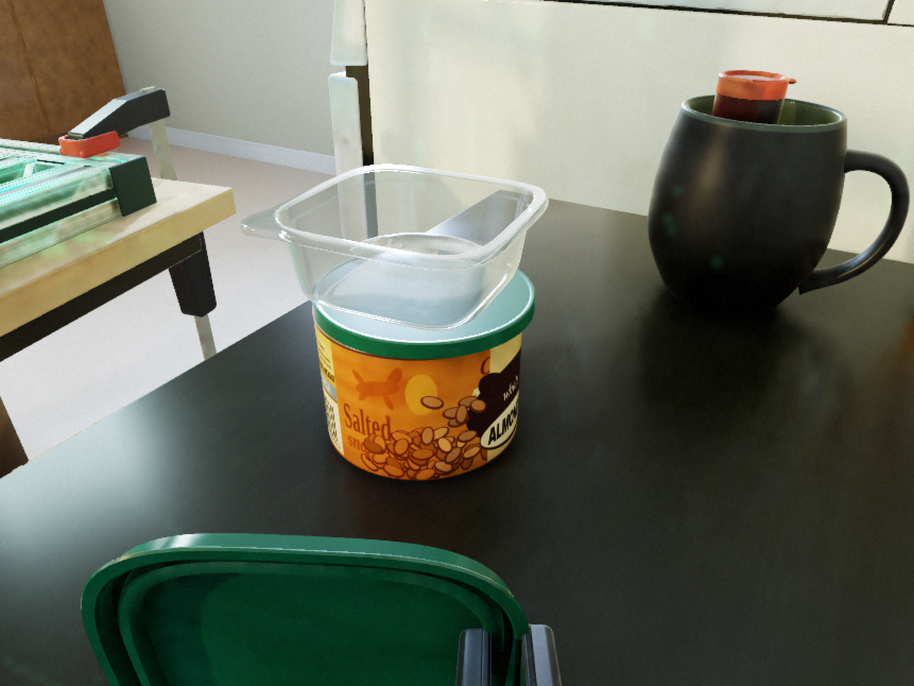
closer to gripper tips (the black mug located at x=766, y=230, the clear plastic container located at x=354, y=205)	clear plastic container
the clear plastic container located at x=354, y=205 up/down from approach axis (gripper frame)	10.3 cm up
